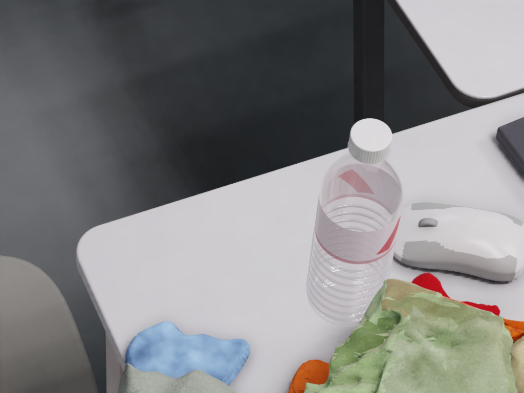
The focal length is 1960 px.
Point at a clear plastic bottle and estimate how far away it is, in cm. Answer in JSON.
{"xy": [339, 235], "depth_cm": 148.4}
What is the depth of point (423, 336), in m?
1.457
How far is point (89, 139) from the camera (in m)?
2.629
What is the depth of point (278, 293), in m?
1.602
